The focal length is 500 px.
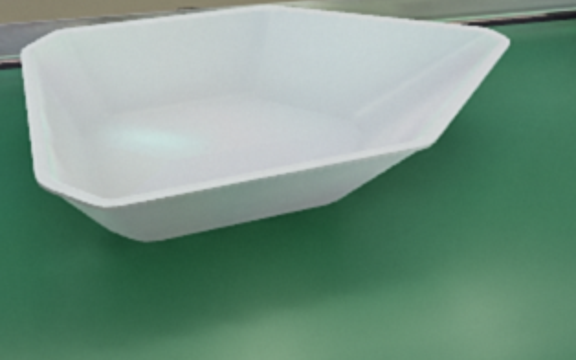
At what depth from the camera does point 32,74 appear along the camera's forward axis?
117 millimetres

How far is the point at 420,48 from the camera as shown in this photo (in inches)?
6.46

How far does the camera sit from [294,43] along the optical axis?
6.53 inches

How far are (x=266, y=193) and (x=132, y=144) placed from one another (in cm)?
5.4

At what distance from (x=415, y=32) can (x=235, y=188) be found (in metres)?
0.09

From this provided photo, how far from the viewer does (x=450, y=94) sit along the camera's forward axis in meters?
0.14

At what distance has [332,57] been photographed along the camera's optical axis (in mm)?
165

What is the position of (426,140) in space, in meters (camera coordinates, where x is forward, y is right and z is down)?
(0.113, 0.027, -0.008)

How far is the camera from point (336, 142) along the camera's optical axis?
0.15 m

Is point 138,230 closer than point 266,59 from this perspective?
Yes

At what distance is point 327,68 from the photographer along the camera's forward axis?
165mm

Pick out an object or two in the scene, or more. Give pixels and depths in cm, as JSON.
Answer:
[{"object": "white tray", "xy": [175, 135], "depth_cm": 14.5}]

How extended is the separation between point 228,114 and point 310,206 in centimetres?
4.8

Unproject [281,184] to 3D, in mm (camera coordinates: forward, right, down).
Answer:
(104, -3, 1)

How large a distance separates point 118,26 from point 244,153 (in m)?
0.06

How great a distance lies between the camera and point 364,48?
0.17 meters

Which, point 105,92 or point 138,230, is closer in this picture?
point 138,230

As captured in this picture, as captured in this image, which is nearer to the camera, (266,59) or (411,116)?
(411,116)
